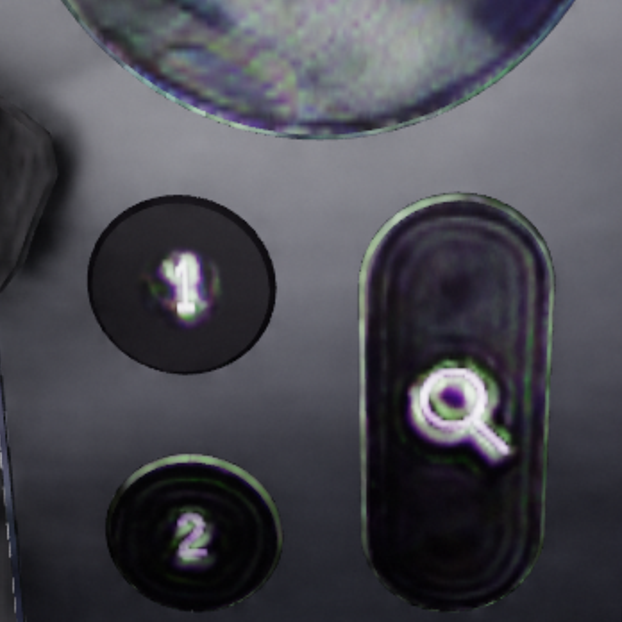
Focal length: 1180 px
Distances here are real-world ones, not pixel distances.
Input: How much distance lies between point <454, 585> and point <579, 469>, point to point? Answer in a sentence.
Output: I get 0.013 m.
Input: Are the camera and point <454, 585> less than 0.04 m apart?
Output: Nope.
Input: How far off is point <497, 351> from whoever took this picture? Tell me briefly.
Output: Roughly 0.081 m from the viewpoint.
Input: I want to know how far point <138, 594> is from point <454, 528>. Tell me briefly.
Output: Straight line: 0.024 m.
